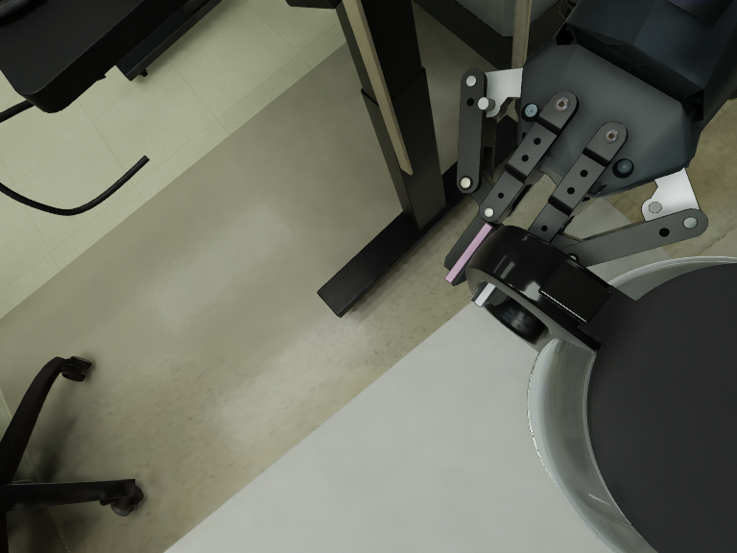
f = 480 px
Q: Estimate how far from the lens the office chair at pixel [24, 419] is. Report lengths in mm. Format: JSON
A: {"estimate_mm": 1083}
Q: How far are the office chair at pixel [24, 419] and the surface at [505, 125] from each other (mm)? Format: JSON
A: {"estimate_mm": 1277}
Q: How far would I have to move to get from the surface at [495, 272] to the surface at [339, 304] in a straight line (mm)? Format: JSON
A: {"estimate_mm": 882}
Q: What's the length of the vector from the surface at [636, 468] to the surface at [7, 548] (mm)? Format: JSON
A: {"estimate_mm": 1312}
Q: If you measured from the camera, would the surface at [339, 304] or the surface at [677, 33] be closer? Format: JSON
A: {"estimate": "surface at [677, 33]"}
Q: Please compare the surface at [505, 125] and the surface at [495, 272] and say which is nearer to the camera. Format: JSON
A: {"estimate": "surface at [495, 272]"}
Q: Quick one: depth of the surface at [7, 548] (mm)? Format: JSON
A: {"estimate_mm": 1024}
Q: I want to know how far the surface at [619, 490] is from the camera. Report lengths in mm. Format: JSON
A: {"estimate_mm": 174}
